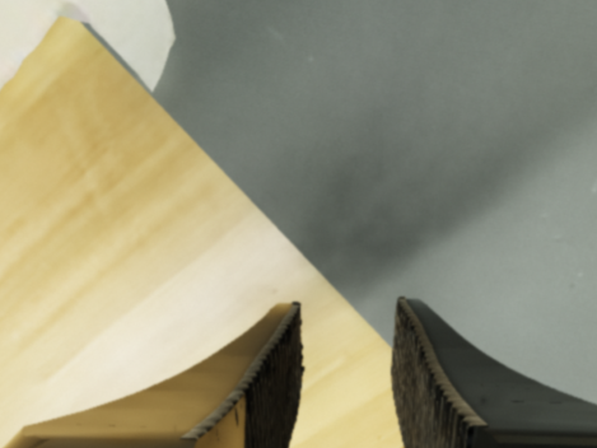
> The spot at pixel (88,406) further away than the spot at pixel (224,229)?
yes
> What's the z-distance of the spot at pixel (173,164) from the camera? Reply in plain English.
Depth: 0.136 m.
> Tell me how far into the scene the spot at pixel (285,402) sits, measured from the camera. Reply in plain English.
The spot at pixel (285,402) sits about 0.093 m away.
